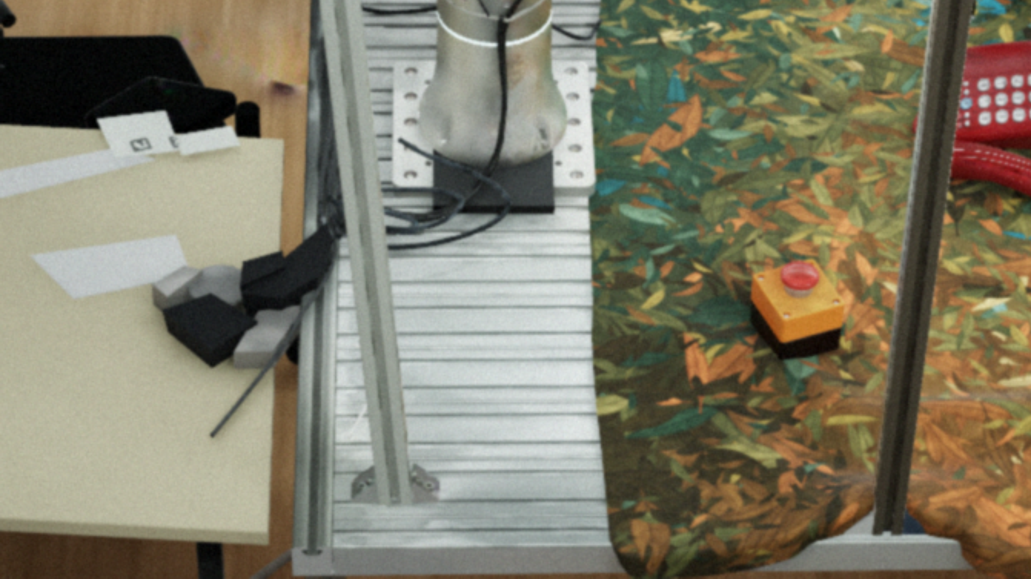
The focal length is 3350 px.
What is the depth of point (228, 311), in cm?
347.2
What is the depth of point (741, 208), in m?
3.62
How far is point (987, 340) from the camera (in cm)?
347.6
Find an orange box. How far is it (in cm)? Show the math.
Location: (779, 298)
Edge pixels: (784, 265), (809, 356)
Apparent size = √((809 − 784)² + (356 − 265)²) = 94 px
Real size ≈ 10.0 cm
Distance = focal length × real size ÷ apparent size = 3350 × 10.0 ÷ 94 = 356.4 cm
